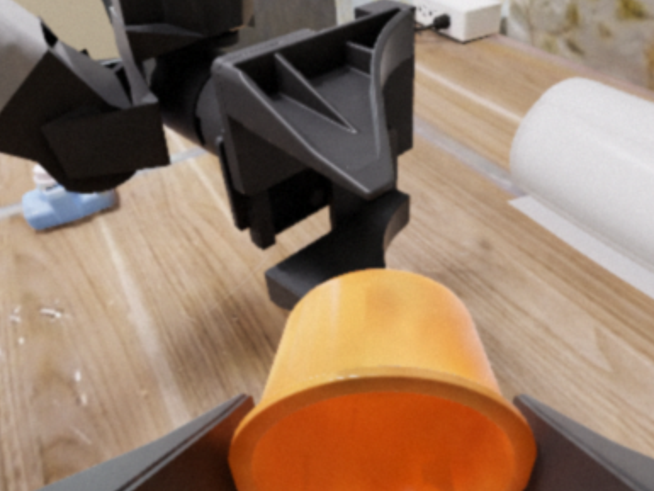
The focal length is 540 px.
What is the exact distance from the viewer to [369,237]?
0.942ft

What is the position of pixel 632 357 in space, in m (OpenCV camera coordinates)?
(0.205, 0.075, 0.339)

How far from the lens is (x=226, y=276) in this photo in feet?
1.527

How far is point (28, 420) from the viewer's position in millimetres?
377

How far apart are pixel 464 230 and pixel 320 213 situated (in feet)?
0.450

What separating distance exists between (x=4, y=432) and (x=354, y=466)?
32.7 centimetres

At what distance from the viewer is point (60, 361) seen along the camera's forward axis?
0.416 metres

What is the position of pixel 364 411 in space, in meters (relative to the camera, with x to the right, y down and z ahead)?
(0.011, 0.046, 0.147)

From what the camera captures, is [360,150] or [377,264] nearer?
[360,150]

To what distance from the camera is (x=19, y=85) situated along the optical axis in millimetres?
265

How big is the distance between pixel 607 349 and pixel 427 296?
293mm

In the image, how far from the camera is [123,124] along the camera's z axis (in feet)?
0.939

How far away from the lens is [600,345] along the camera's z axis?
0.351 metres

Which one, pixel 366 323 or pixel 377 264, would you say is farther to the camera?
pixel 377 264

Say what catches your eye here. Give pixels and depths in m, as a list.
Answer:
- orange cup (396, 374): 0.090 m
- white power box (469, 22): 0.797 m

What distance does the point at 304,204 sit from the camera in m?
0.307

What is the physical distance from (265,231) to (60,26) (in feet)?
5.705

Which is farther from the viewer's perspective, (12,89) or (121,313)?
(121,313)
